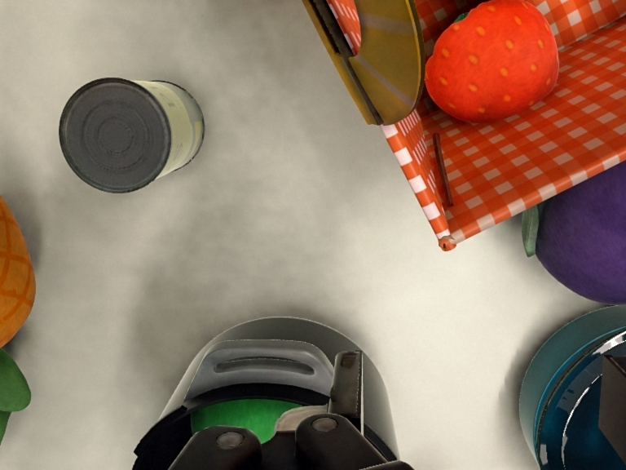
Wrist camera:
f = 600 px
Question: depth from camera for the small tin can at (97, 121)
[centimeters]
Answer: about 22.7cm

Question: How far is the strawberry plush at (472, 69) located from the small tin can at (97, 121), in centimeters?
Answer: about 14.4cm

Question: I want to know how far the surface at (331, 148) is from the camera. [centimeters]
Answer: about 28.8cm

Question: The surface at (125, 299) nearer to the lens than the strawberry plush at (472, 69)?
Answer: nope

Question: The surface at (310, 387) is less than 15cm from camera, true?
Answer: nope

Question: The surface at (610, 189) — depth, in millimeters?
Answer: about 229mm

